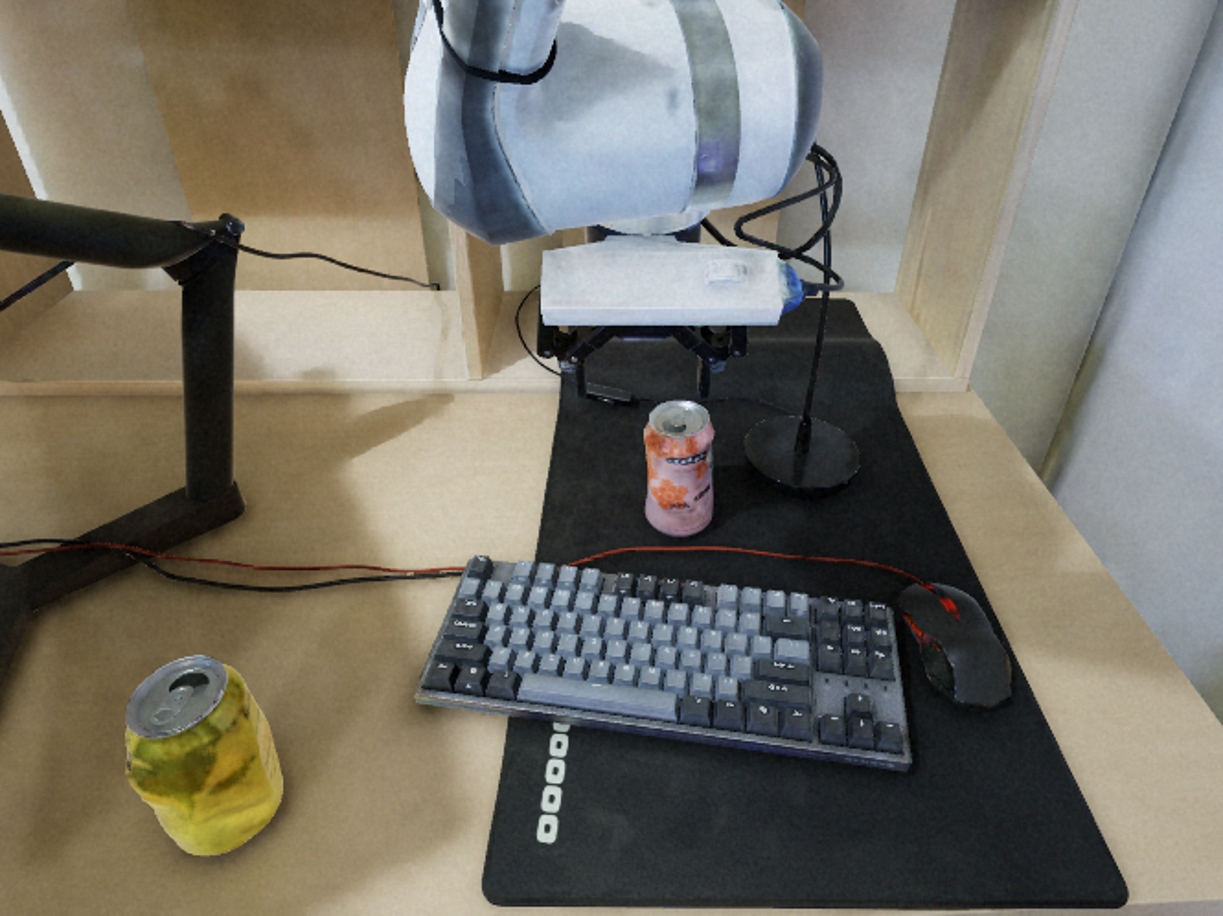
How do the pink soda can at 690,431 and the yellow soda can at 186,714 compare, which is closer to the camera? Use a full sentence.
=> Between the pink soda can at 690,431 and the yellow soda can at 186,714, the one closer to the camera is the yellow soda can.
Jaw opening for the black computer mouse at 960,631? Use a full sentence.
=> The width across the black computer mouse at 960,631 works out to 0.060 metres.
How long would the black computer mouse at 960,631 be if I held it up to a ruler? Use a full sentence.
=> The longest side of the black computer mouse at 960,631 is approximately 0.109 metres.
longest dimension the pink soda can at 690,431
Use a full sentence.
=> The actual length of the pink soda can at 690,431 is close to 0.127 metres.
